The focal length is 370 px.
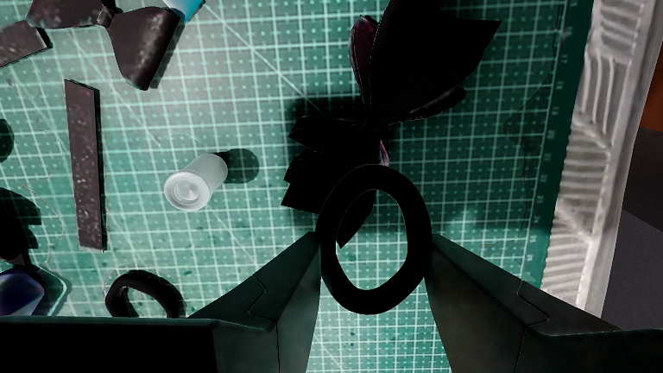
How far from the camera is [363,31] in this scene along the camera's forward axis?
0.443 ft

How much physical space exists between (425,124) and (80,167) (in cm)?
15.3

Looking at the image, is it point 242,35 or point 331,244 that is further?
point 242,35

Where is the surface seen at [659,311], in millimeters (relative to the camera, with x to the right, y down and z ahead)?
(206, 78, 232)

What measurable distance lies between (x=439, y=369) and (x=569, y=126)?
0.144 meters

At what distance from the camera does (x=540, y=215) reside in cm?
17.2

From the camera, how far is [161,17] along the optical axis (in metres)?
0.137

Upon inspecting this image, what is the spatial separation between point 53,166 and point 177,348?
17.3cm

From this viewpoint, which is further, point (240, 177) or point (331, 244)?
point (240, 177)

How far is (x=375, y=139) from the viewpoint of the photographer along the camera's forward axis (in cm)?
13.9

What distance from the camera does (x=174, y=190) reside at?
13.9 cm

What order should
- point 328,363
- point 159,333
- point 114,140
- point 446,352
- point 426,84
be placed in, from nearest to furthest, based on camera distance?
point 159,333
point 446,352
point 426,84
point 114,140
point 328,363

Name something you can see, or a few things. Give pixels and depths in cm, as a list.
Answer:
- small black glitter bow (139, 49): 14.2 cm
- long black glitter strip (84, 129): 15.8 cm
- black hair elastic (417, 246): 10.2 cm
- white glue cap (200, 186): 13.8 cm
- clear patterned sheet (628, 31): 14.5 cm
- large black bow (407, 32): 12.4 cm

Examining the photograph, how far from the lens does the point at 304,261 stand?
85 millimetres

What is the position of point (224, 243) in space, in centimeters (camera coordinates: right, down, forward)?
(-5.2, 2.8, 18.0)

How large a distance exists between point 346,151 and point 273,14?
6.1cm

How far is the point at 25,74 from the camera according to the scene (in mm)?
153

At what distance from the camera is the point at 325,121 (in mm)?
148
